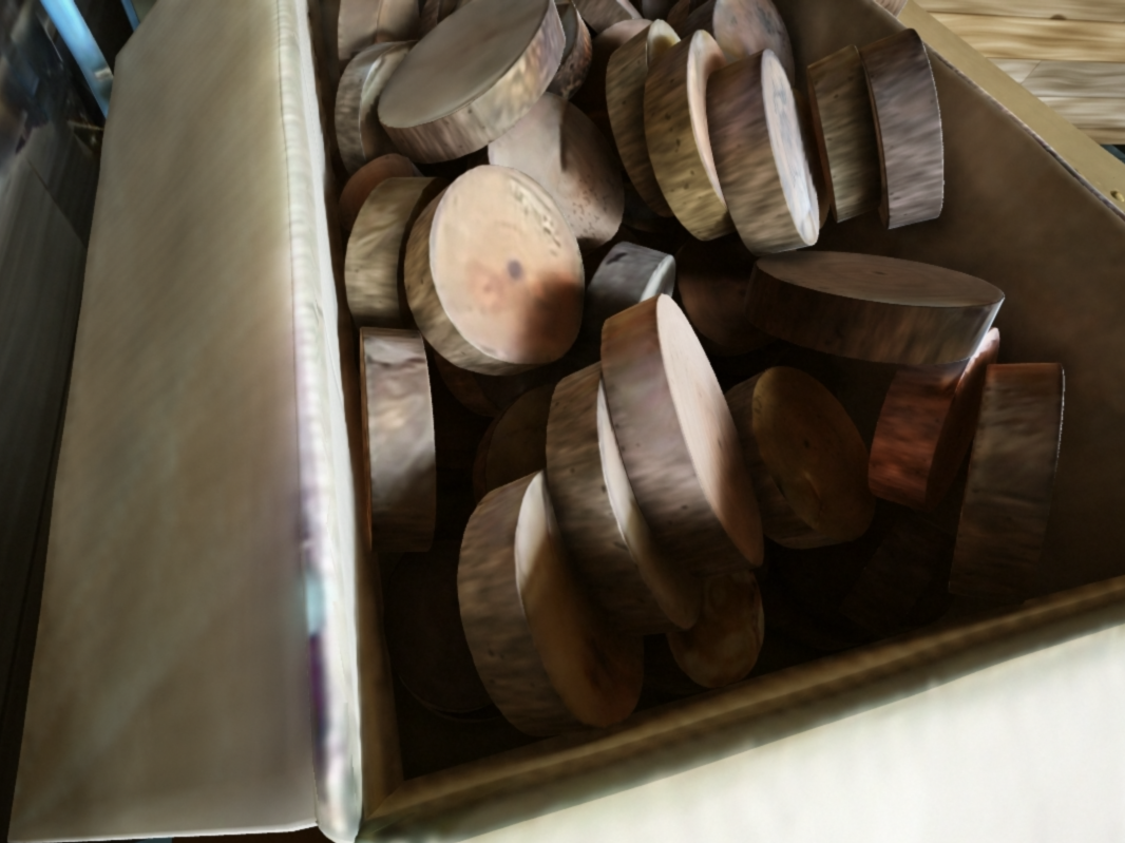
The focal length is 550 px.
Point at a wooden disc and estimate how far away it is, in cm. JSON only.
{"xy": [889, 87], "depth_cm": 19.3}
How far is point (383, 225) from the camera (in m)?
0.18
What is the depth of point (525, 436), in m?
0.18
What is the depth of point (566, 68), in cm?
22.8
